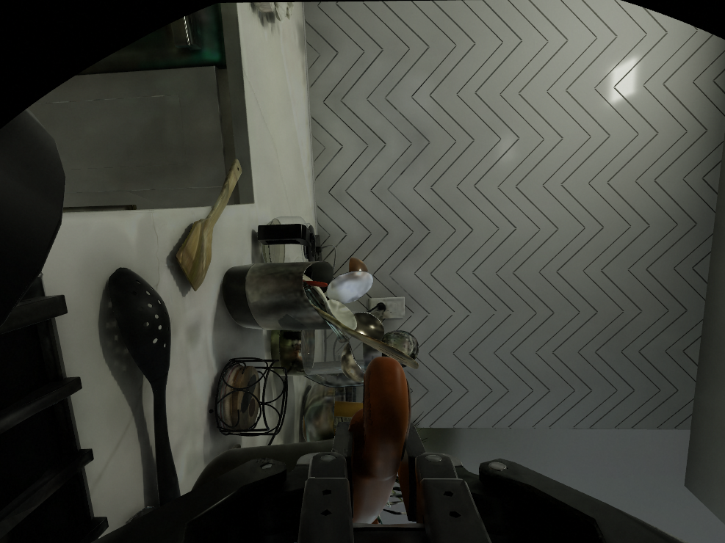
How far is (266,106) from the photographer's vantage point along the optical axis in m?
0.871

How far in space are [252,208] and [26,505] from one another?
583mm

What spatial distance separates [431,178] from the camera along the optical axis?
4.474 ft

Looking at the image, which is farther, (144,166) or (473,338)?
(473,338)

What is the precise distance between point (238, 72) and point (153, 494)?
2.259 ft

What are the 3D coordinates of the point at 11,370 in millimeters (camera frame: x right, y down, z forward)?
(-251, 71, 279)

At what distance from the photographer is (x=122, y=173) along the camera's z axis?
0.807m

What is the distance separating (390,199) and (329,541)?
4.420 feet

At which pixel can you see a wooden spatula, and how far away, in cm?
(200,258), 52.0 cm

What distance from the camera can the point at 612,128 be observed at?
1299 millimetres

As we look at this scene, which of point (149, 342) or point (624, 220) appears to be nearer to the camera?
point (149, 342)

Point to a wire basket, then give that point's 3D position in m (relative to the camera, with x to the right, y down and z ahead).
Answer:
(221, 377), at (-0.207, 0.156, 0.577)

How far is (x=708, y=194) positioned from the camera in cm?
131.5

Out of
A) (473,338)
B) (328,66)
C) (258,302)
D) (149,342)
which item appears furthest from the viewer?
(473,338)

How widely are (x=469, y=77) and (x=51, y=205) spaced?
4.836ft

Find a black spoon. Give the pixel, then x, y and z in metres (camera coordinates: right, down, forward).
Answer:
(153, 372), at (-0.207, 0.100, 0.388)

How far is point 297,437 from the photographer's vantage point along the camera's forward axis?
1.069 m

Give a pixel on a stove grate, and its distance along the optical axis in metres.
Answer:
(62, 407), 0.288 metres

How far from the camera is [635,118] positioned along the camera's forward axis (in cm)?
128.9

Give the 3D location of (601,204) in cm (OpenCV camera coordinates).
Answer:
(80.6, -22.7, 134.2)

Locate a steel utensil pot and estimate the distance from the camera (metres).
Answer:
(261,290), 0.596 metres

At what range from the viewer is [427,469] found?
0.390ft
